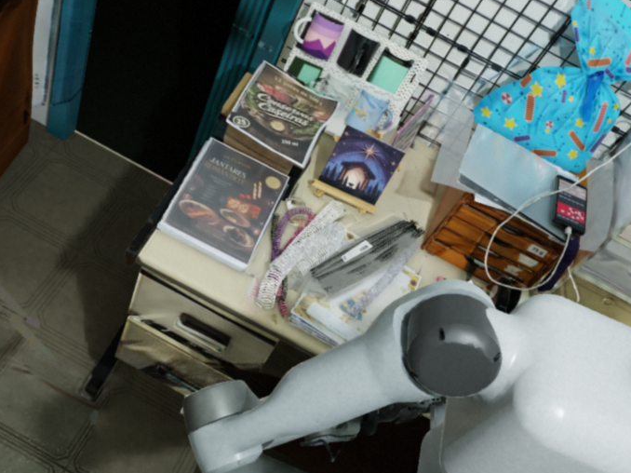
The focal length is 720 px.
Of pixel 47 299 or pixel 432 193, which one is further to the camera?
pixel 47 299

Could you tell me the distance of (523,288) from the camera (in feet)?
5.45

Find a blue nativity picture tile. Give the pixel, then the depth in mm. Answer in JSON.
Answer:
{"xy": [351, 165], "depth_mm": 1712}

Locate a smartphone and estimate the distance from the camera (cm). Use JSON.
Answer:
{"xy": [563, 203], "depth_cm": 165.0}

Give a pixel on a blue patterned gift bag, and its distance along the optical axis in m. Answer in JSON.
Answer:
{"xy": [582, 108], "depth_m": 1.615}

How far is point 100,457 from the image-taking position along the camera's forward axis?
1.91m

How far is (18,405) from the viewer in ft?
6.25

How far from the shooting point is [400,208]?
1842 millimetres

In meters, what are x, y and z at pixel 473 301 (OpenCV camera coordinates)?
(0.175, 0.072, 0.824)

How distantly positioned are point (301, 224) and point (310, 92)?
345mm

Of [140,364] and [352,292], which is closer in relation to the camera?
[352,292]

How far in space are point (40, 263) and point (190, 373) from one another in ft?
2.58

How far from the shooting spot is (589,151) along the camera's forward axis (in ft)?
5.66

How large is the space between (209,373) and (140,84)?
154.7 cm

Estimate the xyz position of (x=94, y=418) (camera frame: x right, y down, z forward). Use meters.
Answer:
(-0.615, 0.507, 1.963)

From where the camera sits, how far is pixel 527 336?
2.675 feet

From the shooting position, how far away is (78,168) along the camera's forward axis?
8.059 ft

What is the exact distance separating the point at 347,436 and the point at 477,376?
0.56 m

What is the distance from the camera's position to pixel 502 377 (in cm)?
80.3
